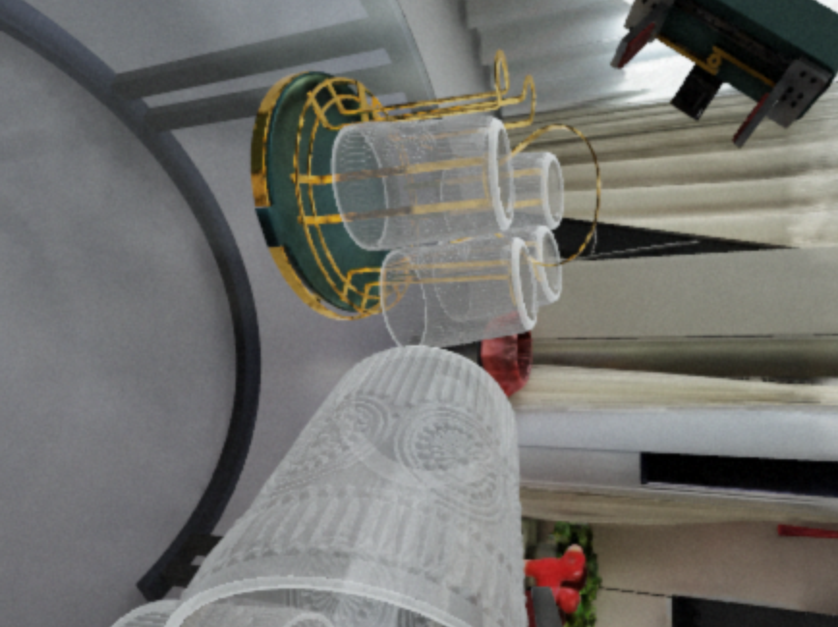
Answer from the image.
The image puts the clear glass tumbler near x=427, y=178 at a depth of 29.2 centimeters.
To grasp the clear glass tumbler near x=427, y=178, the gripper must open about 7.0 centimeters.
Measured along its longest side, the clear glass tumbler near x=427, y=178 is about 11.4 centimeters.
